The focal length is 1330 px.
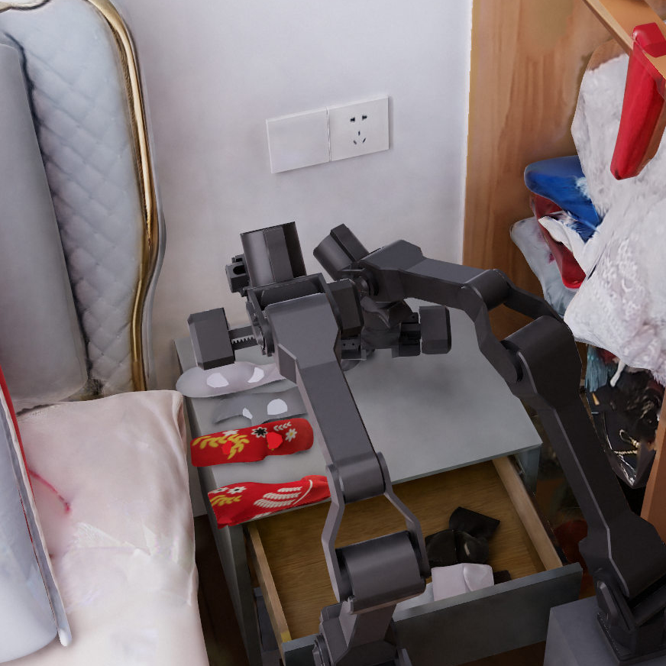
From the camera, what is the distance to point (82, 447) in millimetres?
1569

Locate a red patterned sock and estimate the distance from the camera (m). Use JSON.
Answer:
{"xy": [219, 453], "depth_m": 1.752}

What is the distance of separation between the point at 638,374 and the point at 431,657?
0.44 meters

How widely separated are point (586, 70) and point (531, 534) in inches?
24.25

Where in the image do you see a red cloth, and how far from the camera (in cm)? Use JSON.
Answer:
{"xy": [634, 130], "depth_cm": 142.2}

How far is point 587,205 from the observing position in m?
1.73

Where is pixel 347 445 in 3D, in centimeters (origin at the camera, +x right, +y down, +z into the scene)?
(1.2, 9.8, 116.0)

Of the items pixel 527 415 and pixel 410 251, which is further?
pixel 527 415

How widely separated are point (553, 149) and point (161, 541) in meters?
0.78

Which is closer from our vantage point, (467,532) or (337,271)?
(337,271)

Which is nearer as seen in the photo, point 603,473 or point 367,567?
point 367,567

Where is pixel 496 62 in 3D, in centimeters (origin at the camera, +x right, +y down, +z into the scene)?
(21.1, -35.1, 172.4)

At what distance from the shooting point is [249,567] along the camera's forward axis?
1.88 m

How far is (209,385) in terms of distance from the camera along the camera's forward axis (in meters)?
1.84

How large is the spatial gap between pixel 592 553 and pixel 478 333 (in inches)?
10.65

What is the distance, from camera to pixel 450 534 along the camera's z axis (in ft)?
5.78

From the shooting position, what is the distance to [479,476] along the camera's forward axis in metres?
1.87

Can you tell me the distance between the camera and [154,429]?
64.54 inches

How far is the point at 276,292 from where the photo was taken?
4.249ft
